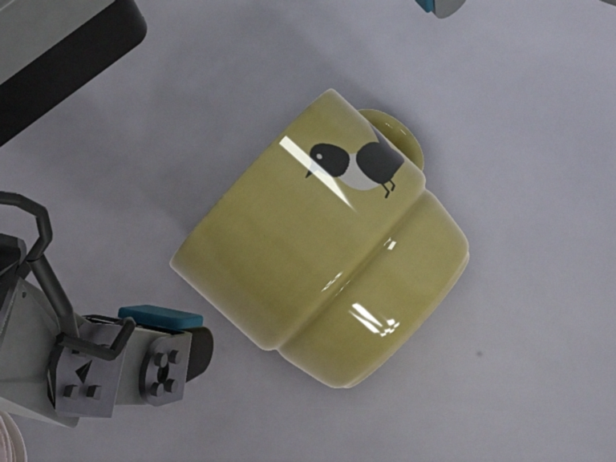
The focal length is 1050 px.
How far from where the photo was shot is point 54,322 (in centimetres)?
23.6

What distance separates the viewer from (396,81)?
17.05 inches

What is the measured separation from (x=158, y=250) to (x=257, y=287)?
0.093 meters

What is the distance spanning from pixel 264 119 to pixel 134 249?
7.5 centimetres

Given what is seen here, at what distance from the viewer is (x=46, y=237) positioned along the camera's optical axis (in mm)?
215

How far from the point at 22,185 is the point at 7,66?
0.218 meters

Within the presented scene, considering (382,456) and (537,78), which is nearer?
(382,456)

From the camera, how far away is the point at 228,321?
41.1 cm

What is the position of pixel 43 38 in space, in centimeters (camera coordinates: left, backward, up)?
(5.5, -22.0, 4.0)

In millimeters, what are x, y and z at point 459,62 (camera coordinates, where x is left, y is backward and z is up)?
(-63, -434, 70)

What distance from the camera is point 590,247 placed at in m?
0.411

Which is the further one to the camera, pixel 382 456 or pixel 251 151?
pixel 251 151

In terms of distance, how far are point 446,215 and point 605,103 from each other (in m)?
0.109

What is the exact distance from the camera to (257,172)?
0.330 m

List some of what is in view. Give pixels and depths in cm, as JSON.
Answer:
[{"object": "yellow mug", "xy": [329, 276], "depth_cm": 33.1}]

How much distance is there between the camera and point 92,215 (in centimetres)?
42.5

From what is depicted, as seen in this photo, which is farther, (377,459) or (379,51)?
(379,51)

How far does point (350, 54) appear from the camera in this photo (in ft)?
1.435
